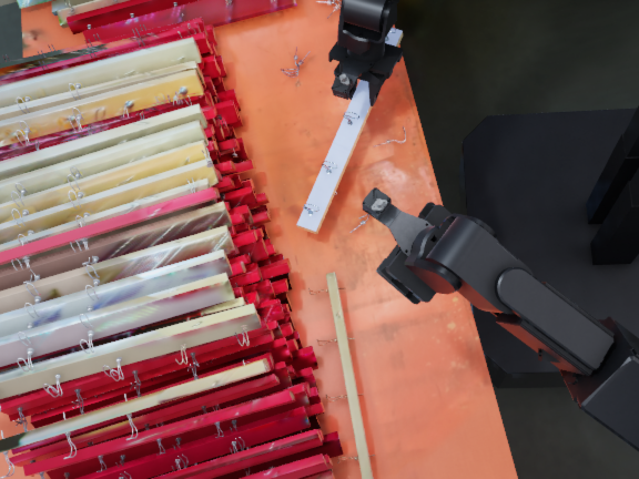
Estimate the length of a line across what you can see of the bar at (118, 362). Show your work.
Physical size ≈ 5.1 cm
Edges: (113, 341), (123, 378)
Size in pixels = √((123 - 113)² + (378 - 341)²) = 38 px
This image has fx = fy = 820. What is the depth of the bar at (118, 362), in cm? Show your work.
Depth = focal length · physical size / size in pixels = 820 · 5.1 / 38 = 110.1 cm
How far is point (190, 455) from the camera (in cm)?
113.6
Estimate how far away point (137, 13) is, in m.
1.506
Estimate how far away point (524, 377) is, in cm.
177.3
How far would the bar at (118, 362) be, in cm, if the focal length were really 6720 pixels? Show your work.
Depth = focal length · physical size / size in pixels = 6720 · 5.1 / 38 = 901.9 cm
